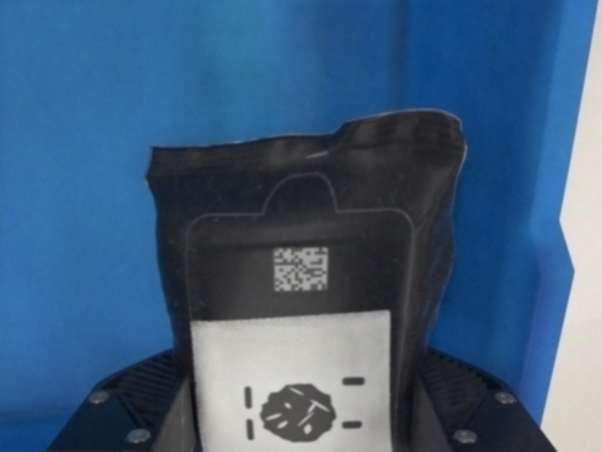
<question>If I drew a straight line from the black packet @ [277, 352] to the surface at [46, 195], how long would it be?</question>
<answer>The distance is about 10.7 cm.</answer>
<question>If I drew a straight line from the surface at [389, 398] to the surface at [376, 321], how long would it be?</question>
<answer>The distance is about 2.6 cm.</answer>
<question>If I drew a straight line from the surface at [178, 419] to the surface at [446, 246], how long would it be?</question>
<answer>The distance is about 8.7 cm.</answer>
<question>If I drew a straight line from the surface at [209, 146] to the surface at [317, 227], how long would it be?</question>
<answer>The distance is about 4.0 cm.</answer>
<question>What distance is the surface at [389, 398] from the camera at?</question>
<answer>16.7 cm.</answer>
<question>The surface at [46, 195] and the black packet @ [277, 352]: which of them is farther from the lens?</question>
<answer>Probably the surface at [46, 195].</answer>
